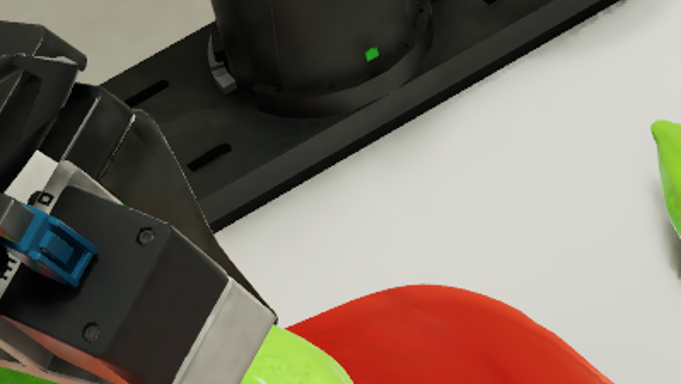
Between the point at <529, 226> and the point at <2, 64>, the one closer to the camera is the point at <2, 64>.
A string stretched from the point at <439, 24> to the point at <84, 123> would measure 0.316 m.
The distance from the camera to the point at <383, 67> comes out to 0.961 m.
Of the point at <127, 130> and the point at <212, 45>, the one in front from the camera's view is the point at <127, 130>.
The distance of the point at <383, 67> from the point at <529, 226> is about 0.070 m.
